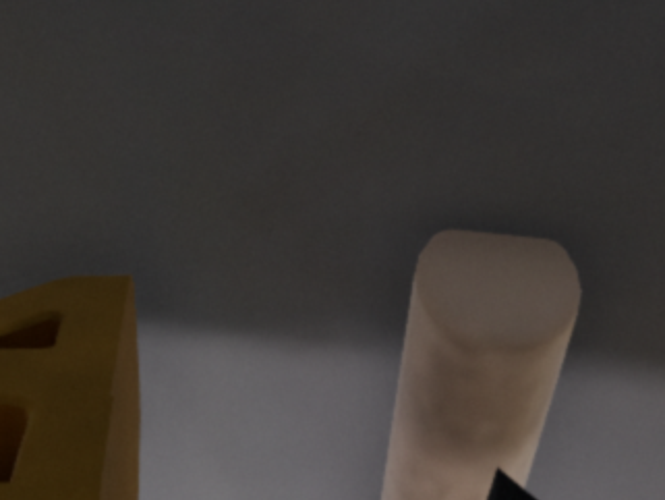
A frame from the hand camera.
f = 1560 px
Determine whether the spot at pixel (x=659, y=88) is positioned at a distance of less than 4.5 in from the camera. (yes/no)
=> Yes
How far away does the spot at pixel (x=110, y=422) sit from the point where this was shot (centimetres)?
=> Close to 8.0 cm.
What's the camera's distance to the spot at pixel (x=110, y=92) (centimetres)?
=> Close to 9.5 cm.
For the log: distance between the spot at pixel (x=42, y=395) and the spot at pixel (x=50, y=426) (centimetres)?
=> approx 0.4 cm
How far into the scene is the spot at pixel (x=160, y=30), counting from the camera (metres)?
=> Roughly 0.089 m from the viewpoint.
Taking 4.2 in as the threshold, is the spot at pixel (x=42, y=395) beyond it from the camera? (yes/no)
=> No
